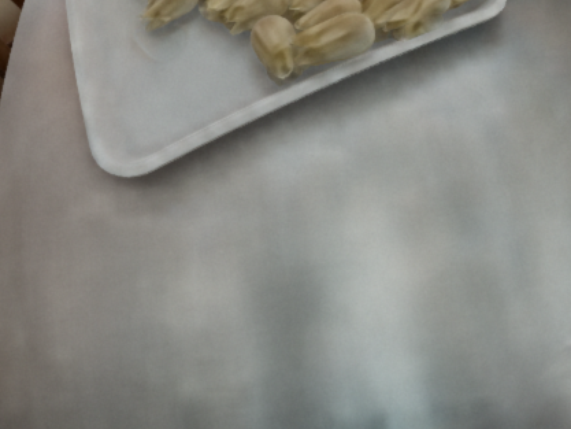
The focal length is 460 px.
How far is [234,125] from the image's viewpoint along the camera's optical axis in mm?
279

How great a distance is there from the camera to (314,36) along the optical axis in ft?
0.900

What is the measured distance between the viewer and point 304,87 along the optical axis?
0.917 feet

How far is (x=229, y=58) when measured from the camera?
0.316 metres

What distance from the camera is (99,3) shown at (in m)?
0.361

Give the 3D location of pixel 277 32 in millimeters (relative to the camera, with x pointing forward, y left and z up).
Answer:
(285, 8, 117)

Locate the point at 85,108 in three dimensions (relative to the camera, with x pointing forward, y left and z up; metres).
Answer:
(0.304, 0.144, 0.071)

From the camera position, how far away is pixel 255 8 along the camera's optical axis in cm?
30.2

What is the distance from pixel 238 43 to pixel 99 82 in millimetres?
109

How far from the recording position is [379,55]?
278 mm

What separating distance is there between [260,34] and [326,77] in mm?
53

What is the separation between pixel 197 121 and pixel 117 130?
0.060 m

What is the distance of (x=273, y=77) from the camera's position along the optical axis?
0.969 ft

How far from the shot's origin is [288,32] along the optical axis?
28.8cm

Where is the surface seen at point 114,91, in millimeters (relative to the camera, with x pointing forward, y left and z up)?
(324, 130, 89)
